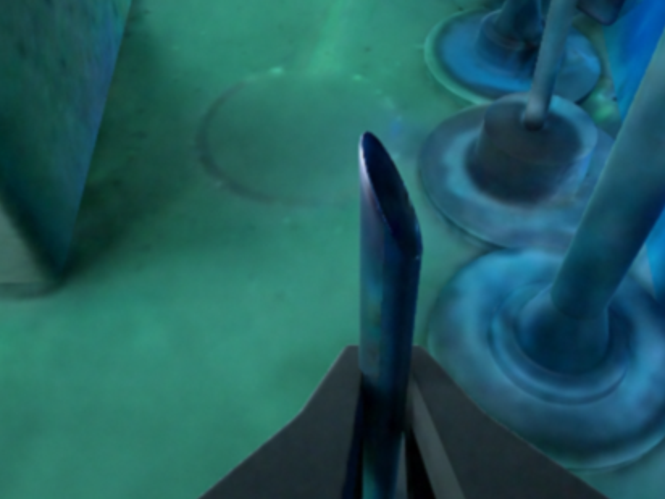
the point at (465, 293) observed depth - 29.8 centimeters
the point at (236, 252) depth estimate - 32.4 centimeters
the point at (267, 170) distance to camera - 36.0 centimeters
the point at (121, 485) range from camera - 25.3 centimeters
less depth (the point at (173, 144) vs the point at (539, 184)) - the point at (539, 184)
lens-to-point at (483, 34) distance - 39.9 centimeters
